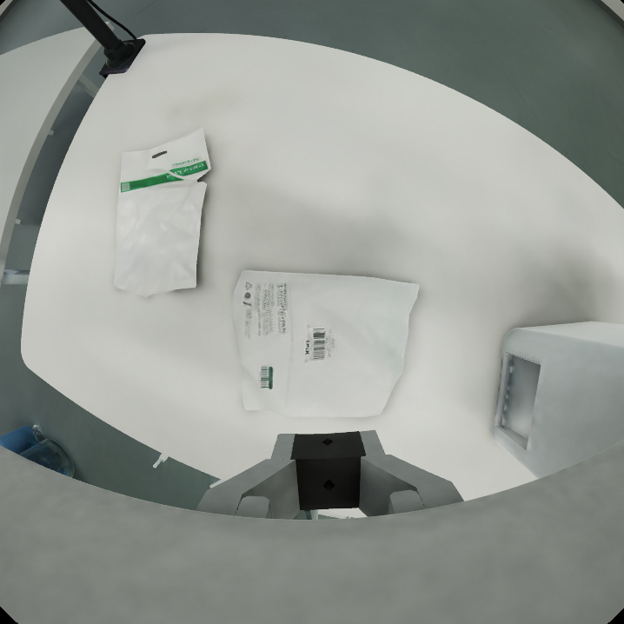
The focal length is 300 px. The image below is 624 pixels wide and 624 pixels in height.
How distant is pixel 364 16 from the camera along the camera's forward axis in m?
0.957

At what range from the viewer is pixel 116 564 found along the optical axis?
0.022 m

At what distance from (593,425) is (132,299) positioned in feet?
1.614

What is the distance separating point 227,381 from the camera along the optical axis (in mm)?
329

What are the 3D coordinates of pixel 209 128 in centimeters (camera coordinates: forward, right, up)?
(30.7, -12.8, 22.7)

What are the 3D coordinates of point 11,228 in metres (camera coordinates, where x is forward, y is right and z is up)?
(0.340, -0.563, 0.153)

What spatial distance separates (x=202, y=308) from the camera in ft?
1.061

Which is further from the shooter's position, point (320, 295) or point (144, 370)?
point (144, 370)

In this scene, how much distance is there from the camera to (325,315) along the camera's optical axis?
0.307 metres

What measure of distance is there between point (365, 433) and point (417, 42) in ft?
5.523

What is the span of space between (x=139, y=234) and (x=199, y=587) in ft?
1.203

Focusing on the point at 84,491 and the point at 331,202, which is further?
the point at 331,202

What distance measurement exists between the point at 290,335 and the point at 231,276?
3.60 inches

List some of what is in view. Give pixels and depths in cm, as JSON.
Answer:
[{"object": "white plastic bag", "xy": [311, 360], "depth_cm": 31.2}]

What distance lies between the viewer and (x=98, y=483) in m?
1.169

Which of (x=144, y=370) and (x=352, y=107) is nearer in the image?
(x=352, y=107)

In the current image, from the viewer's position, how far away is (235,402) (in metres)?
0.331

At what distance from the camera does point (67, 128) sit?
1.025 m
